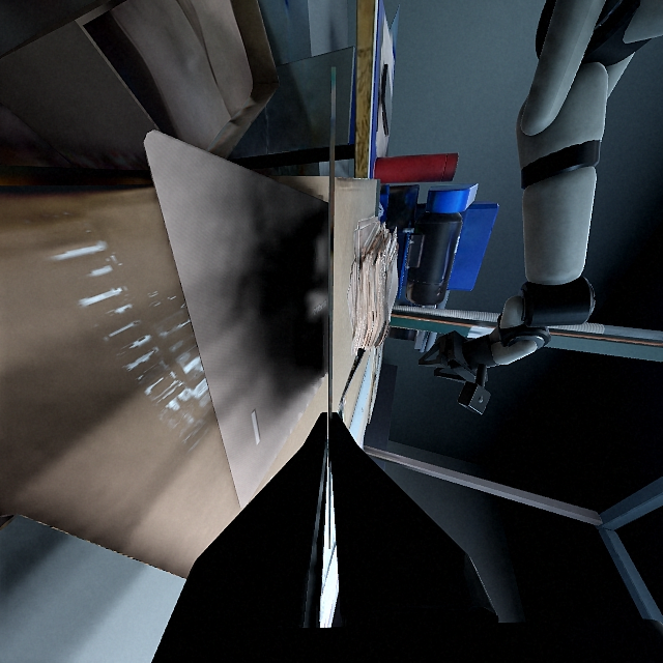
Compared with the red bottle at (432, 170), is the slotted plate at (330, 400) farther from the camera? Return a boolean.
False

So how much further back is pixel (643, 597) than the flat sheet at (251, 332), then in millimetres?
Roughly 615 mm

How far away from the viewer does pixel (596, 62) sit in millimetres?
Roughly 212 mm

Range to pixel (196, 502) in millimetres?
Roughly 117 mm

